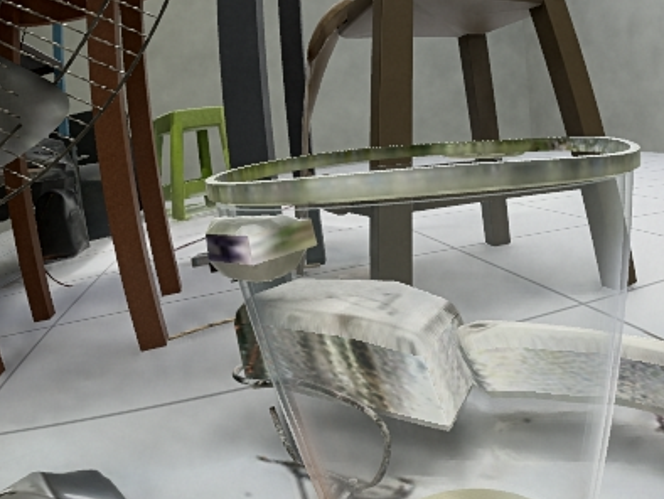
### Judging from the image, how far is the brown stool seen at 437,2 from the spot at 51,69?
Close to 1646 mm.

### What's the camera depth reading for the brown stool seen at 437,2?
586 mm from the camera.

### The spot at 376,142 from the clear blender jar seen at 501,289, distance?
Looks like 462 mm.

